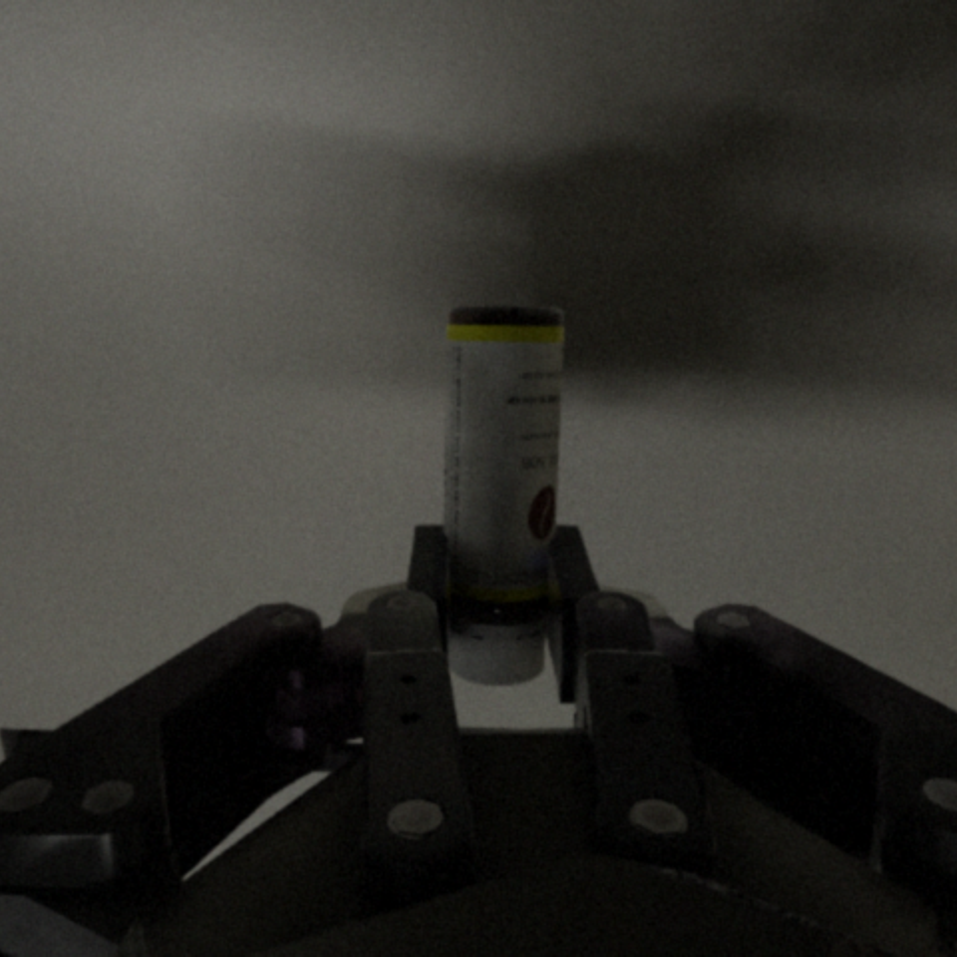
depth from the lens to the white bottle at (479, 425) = 16.9 cm
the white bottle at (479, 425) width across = 2.3 cm
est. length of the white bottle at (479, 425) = 6.7 cm
